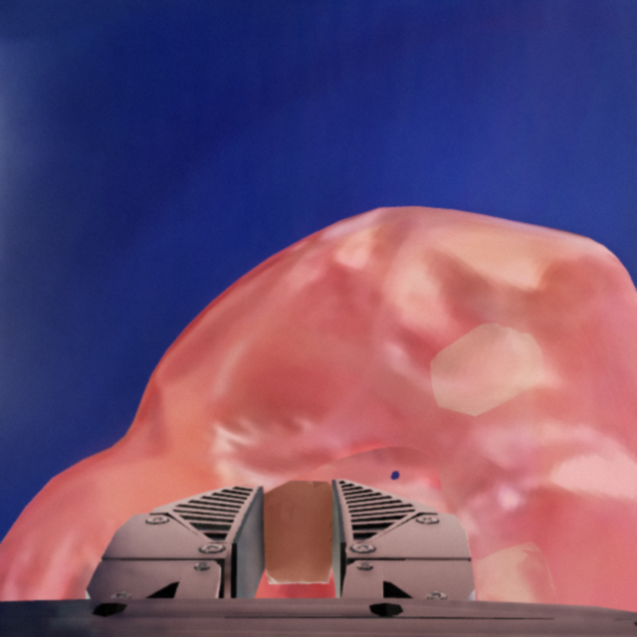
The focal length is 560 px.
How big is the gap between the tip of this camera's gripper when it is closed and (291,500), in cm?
1.4

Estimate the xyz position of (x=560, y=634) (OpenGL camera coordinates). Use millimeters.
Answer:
(19, -25, -44)

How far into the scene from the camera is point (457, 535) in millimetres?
122

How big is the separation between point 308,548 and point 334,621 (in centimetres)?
13.0

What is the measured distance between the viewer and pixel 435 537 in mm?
121

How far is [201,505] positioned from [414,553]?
6.3 centimetres

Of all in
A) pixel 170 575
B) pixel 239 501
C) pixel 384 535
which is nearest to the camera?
pixel 170 575

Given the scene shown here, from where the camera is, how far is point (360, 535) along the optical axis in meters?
0.12

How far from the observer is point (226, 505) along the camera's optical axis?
0.15m

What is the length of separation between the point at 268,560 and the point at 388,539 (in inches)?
2.58

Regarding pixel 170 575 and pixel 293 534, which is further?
pixel 293 534

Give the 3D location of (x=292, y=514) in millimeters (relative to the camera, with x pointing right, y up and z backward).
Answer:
(-8, -59, -168)

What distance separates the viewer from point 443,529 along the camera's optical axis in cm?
12.8

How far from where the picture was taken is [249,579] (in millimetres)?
141

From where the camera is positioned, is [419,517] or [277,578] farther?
[277,578]

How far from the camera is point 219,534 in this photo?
0.12m

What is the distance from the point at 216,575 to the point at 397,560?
3.4cm

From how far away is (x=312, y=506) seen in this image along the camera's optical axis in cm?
16.9

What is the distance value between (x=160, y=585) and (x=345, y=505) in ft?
0.21

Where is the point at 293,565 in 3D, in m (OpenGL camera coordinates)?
(-0.008, -0.076, -0.170)

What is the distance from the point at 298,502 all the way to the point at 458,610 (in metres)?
0.13

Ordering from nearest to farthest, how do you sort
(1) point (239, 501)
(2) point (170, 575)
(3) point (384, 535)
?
(2) point (170, 575) < (3) point (384, 535) < (1) point (239, 501)

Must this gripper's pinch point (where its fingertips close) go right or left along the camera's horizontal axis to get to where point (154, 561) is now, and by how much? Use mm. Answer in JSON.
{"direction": "left", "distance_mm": 25}

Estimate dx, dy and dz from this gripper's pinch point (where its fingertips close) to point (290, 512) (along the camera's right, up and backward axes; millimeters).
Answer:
(-2, 7, 11)

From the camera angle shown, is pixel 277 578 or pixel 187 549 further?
pixel 277 578

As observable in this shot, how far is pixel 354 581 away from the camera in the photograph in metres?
0.09
